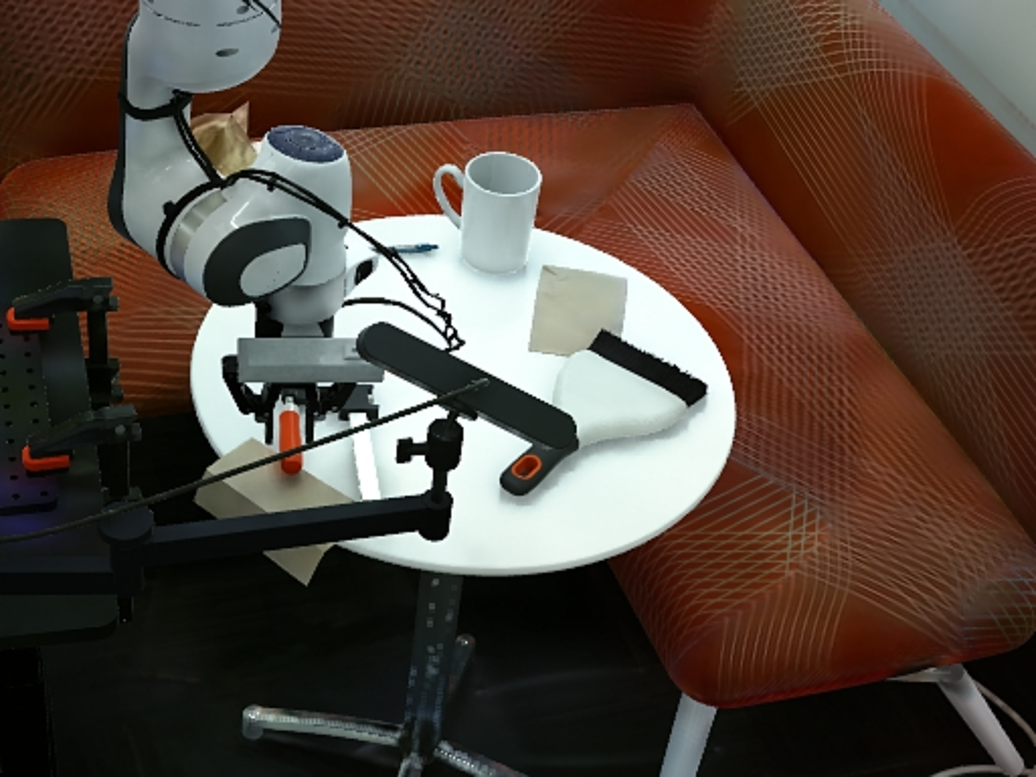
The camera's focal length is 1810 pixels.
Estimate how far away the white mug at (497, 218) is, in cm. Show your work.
Actual size ≈ 14.4 cm
Endpoints: (480, 155), (512, 272)
Size in the image = sqrt((512 - 480)^2 + (272 - 155)^2) = 121 px
Depth = focal length * actual size / size in the image = 1810 * 14.4 / 121 = 215.4 cm
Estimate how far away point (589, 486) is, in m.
1.903
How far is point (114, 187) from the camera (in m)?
1.601
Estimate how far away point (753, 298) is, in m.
2.684
